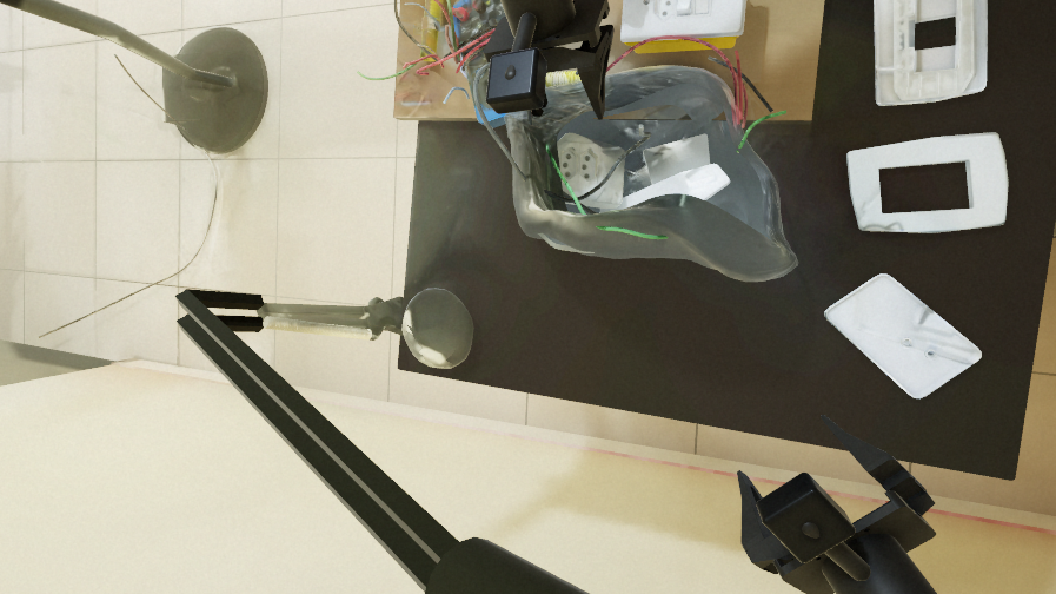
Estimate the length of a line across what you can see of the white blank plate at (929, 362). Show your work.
Real span ~ 6.9 cm
Opposite edges: (875, 363), (928, 306)
Apparent span = sqrt((928 - 875)**2 + (363 - 306)**2) = 78 px
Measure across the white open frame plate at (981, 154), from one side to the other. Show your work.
Real span ~ 8.6 cm
Opposite edges: (923, 139), (934, 233)
Apparent span = sqrt((934 - 923)**2 + (233 - 139)**2) = 95 px
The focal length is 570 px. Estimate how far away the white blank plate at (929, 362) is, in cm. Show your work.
Depth = focal length * real span / apparent span = 570 * 6.9 / 78 = 50.4 cm
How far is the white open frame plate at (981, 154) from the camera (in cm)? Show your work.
Depth = focal length * real span / apparent span = 570 * 8.6 / 95 = 51.6 cm
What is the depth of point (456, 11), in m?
0.602
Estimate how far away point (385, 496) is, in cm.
29.7
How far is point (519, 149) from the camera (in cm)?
52.1
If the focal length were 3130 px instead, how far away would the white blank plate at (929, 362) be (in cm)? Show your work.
Depth = focal length * real span / apparent span = 3130 * 6.9 / 78 = 276.9 cm
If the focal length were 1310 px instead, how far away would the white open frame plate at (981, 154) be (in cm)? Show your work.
Depth = focal length * real span / apparent span = 1310 * 8.6 / 95 = 118.6 cm
